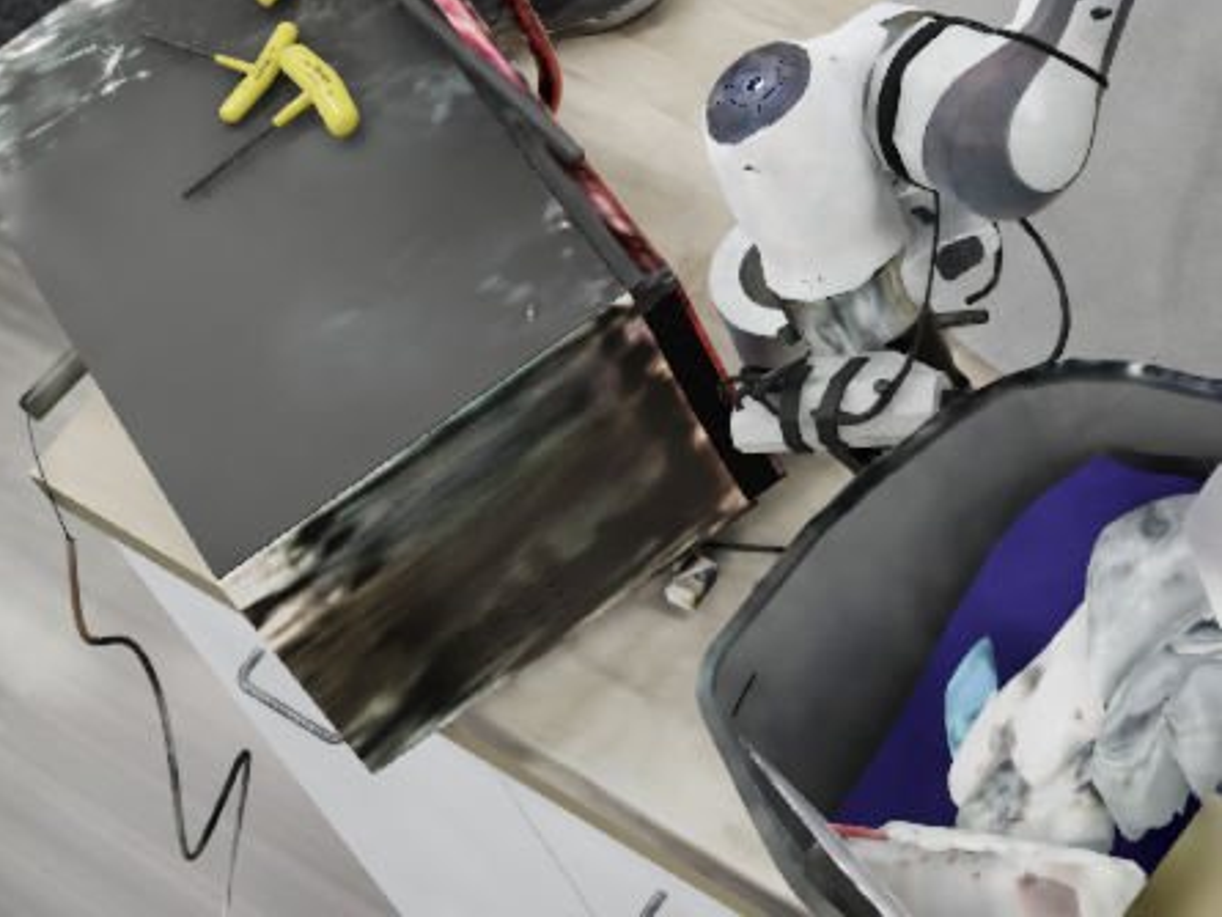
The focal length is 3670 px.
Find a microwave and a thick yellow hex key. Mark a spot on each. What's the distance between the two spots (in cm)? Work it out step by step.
Microwave: at (399, 402), depth ≈ 218.0 cm
Thick yellow hex key: at (336, 108), depth ≈ 229.3 cm
Gap across the image ≈ 18.6 cm
Depth gap = 229.3 − 218.0 = 11.3 cm
Distance = √(gap across the image² + depth gap²) = √(18.6² + 11.3²) = 21.8 cm
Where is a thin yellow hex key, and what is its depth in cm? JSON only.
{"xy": [240, 97], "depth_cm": 233.6}
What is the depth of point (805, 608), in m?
2.03
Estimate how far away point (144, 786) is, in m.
3.48
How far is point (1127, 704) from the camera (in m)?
1.93
